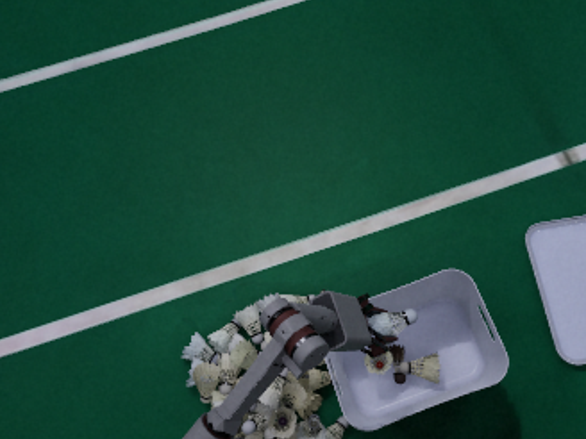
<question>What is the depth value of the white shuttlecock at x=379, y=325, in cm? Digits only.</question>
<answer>105</answer>
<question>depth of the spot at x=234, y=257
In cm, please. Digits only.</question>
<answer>150</answer>
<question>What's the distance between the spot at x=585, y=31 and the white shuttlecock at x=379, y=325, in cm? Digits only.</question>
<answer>111</answer>
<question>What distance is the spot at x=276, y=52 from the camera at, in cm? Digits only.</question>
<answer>173</answer>
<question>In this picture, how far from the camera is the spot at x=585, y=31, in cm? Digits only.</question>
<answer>161</answer>
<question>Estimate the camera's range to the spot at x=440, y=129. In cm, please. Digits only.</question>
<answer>156</answer>
